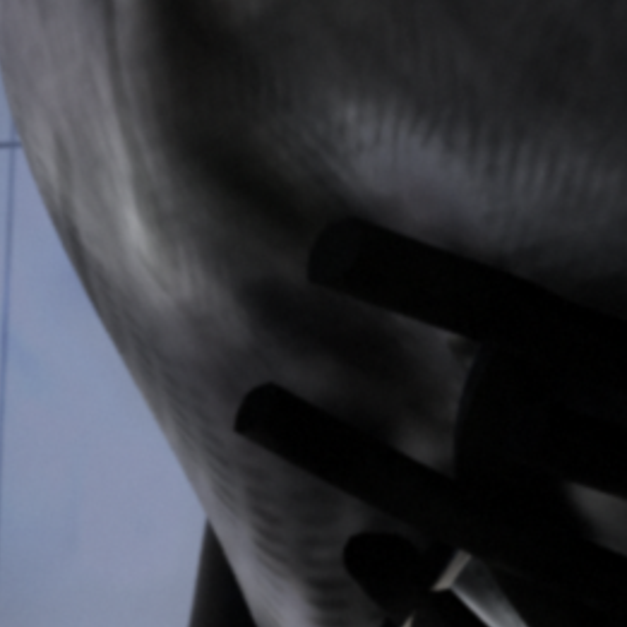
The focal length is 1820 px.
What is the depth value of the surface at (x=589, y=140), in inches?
Maybe 2.6 inches.
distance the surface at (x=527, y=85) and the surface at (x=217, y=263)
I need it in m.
Roughly 0.029 metres in a straight line.
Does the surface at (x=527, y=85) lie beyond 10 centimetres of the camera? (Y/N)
N
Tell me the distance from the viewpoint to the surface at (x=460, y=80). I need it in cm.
That's 6.9 centimetres.
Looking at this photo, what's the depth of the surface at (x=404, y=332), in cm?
The surface at (x=404, y=332) sits about 9.1 centimetres away.
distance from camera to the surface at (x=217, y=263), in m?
It's 0.092 metres away.
